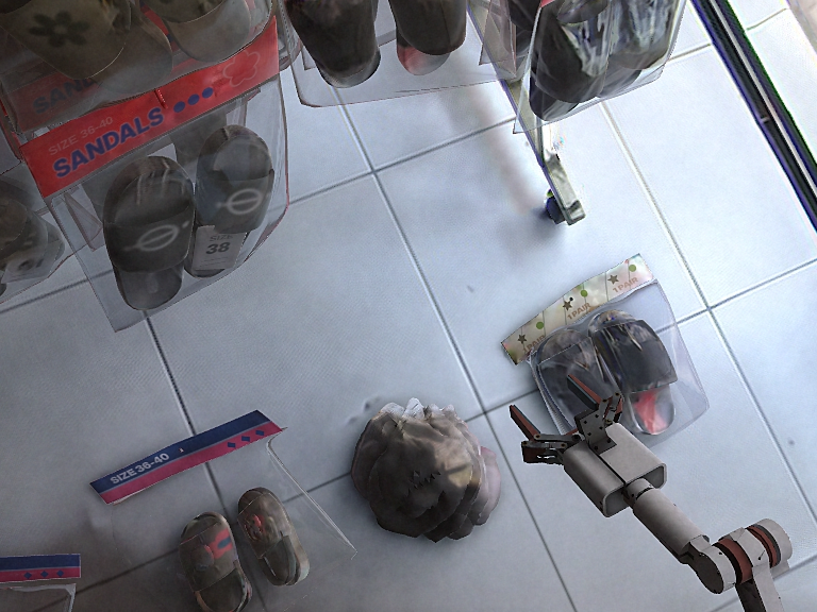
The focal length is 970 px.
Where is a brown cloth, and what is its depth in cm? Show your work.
Pixel: (431, 463)
Edge pixels: (373, 416), (472, 530)
Span in pixels = √((472 - 373)² + (530 - 416)²) = 151 px
Real span ≈ 20.9 cm
Depth = focal length · real span / span in pixels = 970 · 20.9 / 151 = 134.3 cm
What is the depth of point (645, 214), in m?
1.558
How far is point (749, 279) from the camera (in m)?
1.557
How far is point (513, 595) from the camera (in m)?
1.396
